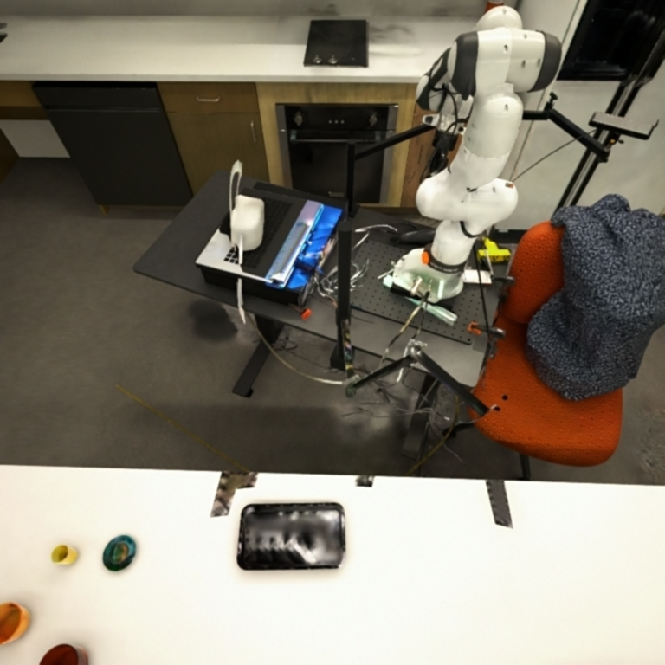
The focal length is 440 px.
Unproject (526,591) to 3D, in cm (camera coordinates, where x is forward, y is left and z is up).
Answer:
(96.8, -42.4, -56.6)

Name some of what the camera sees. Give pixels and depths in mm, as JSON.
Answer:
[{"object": "black tray", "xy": [269, 542], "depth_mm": 1023}, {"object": "laptop", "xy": [282, 246], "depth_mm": 1434}, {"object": "white vr headset", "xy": [251, 233], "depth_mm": 1373}, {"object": "dark green dish", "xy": [113, 558], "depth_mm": 989}, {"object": "dishwasher door", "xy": [125, 120], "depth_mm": 2215}, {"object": "dark grey power adapter", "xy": [429, 238], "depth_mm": 1584}]

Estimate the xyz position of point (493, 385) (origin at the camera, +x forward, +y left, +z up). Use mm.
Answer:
(1554, -563, -187)

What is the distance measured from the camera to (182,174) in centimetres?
246.9

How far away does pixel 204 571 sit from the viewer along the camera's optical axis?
99.3 cm

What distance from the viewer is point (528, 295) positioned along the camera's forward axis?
1.51 metres

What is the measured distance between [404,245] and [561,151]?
1.11 metres

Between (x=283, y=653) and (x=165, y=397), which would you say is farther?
(x=165, y=397)

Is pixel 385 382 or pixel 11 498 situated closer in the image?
pixel 11 498

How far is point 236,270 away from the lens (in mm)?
1378

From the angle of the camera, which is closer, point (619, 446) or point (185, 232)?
point (185, 232)

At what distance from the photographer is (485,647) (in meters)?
0.91

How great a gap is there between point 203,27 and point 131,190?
949 mm

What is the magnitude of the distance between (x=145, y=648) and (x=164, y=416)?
1.21 metres

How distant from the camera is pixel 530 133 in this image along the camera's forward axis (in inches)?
81.17

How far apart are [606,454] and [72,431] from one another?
7.041 ft

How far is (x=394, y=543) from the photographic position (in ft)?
3.36

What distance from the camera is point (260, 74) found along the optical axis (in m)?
2.02
